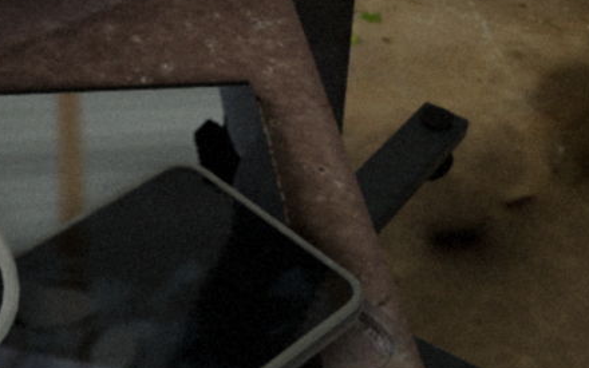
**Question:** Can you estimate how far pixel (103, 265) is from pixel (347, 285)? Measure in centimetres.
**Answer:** That's roughly 6.7 centimetres.

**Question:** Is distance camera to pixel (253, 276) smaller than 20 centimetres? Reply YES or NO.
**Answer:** NO

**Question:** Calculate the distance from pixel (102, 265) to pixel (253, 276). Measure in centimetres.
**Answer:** Roughly 4.1 centimetres.

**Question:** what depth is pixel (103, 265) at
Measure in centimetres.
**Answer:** Around 25.9 centimetres.

